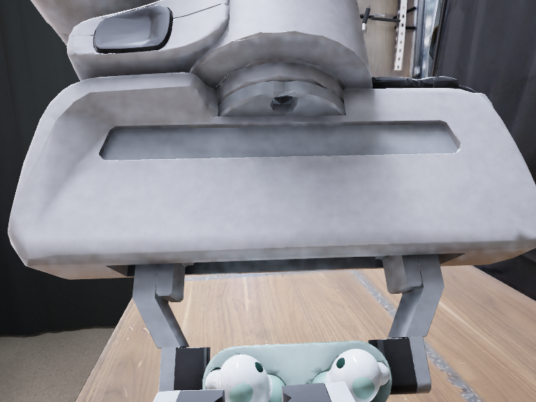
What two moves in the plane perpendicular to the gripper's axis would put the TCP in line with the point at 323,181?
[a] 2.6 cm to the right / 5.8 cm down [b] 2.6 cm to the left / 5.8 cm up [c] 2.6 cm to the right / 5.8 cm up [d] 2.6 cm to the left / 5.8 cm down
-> c
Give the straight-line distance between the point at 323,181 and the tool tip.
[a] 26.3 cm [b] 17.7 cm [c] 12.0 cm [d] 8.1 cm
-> d
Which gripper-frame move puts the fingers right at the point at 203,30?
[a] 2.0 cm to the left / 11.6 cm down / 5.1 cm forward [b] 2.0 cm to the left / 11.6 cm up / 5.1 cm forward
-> b
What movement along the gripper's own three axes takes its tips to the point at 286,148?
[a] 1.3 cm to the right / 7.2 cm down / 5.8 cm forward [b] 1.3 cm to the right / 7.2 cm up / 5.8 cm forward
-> b
